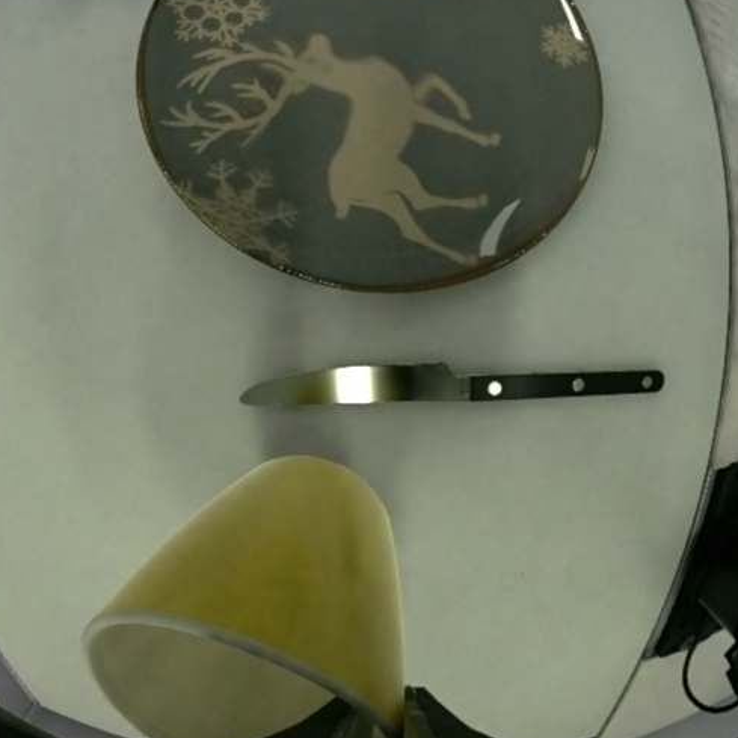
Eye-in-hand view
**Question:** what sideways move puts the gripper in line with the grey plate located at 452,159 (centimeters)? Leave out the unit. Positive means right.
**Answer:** +2.8

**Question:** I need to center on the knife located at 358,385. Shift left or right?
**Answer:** left

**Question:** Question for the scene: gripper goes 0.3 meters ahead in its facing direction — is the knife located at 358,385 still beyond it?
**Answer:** no

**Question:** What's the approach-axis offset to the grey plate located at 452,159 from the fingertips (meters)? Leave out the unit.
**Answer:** 0.119

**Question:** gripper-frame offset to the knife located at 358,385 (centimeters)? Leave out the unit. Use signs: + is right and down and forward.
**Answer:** (-1.5, -4.9, +12.5)

